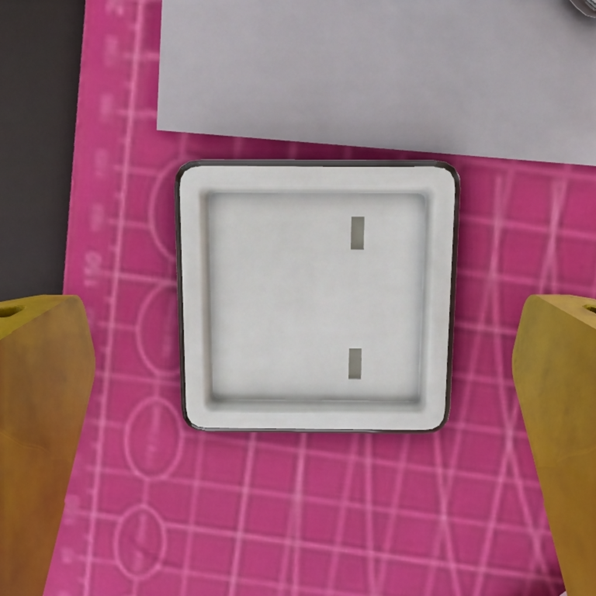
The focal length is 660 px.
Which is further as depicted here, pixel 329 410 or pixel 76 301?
pixel 329 410

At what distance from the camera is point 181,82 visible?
0.388 ft

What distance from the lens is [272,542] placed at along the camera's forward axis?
5.35 inches

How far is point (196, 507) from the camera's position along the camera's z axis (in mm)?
135

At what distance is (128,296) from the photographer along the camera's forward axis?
127mm

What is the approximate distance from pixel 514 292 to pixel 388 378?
29mm

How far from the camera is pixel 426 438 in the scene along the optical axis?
0.430ft

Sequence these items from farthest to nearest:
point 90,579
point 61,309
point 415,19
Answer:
point 90,579 → point 415,19 → point 61,309

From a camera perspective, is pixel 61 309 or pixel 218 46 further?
pixel 218 46

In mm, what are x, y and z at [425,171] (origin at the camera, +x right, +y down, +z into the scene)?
(22, -22, 115)

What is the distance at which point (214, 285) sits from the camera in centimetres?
12.3

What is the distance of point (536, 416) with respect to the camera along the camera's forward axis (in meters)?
0.093

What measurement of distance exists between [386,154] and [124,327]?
0.195 ft

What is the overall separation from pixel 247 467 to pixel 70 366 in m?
0.052

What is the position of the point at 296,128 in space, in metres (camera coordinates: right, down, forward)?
(0.000, -0.031, 0.119)

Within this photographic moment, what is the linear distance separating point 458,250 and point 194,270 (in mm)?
49

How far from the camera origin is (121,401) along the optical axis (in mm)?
131
